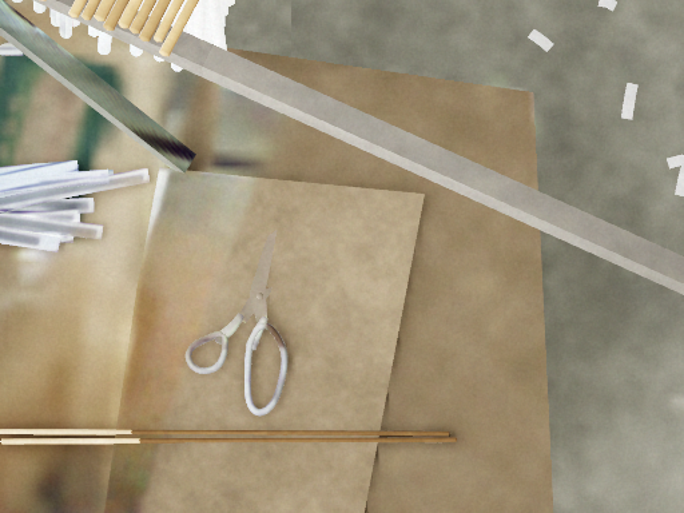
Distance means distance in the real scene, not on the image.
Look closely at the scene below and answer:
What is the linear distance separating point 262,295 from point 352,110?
305mm

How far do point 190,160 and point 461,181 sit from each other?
1.229 ft

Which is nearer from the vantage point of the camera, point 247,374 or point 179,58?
point 179,58

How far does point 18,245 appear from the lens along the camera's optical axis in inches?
72.13

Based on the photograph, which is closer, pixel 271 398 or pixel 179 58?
pixel 179 58

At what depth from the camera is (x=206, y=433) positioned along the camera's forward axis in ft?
5.884

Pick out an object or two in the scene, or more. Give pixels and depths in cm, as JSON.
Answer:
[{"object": "scissors", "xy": [257, 298], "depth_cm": 183.1}, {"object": "thin flat strip", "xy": [39, 194], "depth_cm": 184.6}]

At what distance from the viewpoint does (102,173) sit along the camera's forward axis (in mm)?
1856

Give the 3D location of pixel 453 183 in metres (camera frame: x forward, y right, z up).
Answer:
(1.584, 0.094, 0.061)

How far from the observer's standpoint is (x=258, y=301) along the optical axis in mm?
1831

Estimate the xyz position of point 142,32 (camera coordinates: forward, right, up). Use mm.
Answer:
(1591, -168, 189)

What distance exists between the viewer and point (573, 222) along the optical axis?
1573mm

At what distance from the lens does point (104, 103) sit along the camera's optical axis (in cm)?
179.4

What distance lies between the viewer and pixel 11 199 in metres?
1.842

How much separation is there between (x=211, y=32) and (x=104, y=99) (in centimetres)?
12.0

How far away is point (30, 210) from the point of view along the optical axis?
184.3cm

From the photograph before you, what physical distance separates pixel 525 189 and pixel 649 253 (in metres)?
0.116
